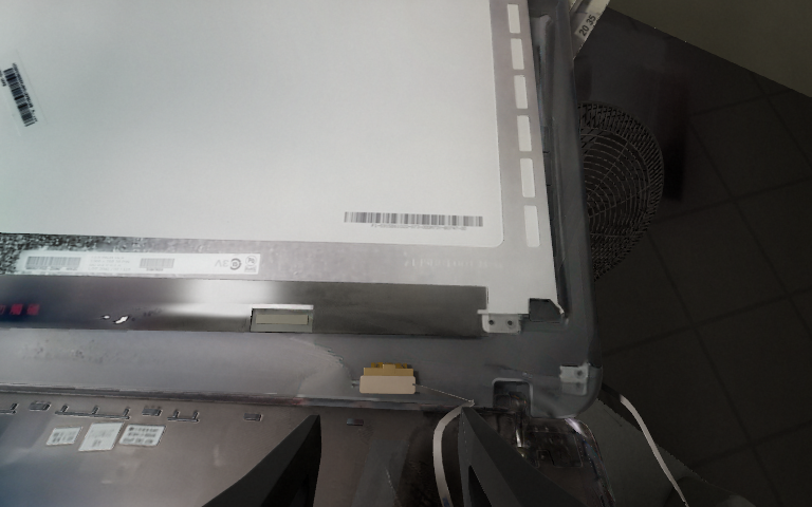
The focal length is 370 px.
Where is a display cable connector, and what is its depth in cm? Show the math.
Location: (398, 378)
Edges: (360, 378), (415, 378)
Apparent size = 415 - 360 = 55 px
Real size ≈ 2.2 cm
Distance = focal length · real size / apparent size = 370 · 2.2 / 55 = 14.8 cm
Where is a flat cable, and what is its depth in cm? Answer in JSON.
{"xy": [446, 419], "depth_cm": 14.3}
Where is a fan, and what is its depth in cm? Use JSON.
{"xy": [607, 217], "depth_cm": 82.3}
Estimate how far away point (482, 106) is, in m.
0.189
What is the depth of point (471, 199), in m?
0.174
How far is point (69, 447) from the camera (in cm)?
14.5
